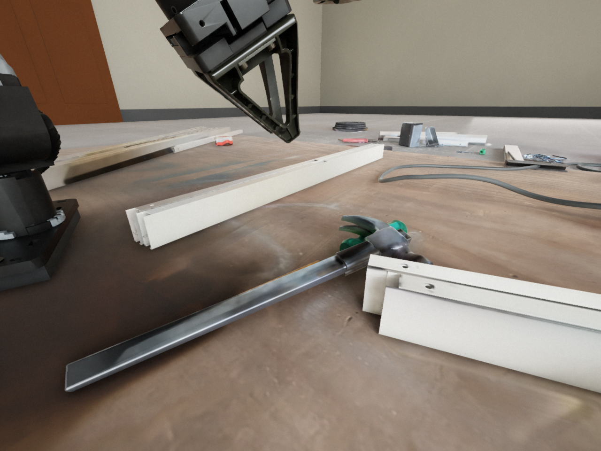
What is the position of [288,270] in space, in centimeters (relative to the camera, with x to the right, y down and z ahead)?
(-1.2, 4.6, 27.0)

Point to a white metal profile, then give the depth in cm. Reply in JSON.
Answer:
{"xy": [377, 273], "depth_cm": 19.7}

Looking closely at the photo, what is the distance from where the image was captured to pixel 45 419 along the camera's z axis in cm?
14.3

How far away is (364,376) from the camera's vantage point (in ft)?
0.541

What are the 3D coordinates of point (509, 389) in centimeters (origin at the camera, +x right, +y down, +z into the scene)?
(12.4, 9.7, 15.7)

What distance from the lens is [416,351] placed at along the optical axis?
0.596ft

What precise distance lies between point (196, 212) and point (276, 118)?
0.587 ft

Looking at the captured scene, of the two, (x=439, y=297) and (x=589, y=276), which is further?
(x=589, y=276)

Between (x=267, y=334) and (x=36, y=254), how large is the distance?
0.234m

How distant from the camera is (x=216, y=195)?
1.188 feet

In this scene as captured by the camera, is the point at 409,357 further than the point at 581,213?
No

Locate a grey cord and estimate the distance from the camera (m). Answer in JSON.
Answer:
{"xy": [465, 176], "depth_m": 0.433}

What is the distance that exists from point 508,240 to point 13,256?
530 mm

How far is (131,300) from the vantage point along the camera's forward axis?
0.230 metres

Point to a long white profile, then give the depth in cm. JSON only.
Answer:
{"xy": [551, 345], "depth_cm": 15.3}

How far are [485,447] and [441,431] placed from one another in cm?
1.9

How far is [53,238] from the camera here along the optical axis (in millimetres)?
281

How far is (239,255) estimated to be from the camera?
29.8cm

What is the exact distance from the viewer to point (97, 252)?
1.001ft

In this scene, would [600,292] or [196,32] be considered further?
[600,292]
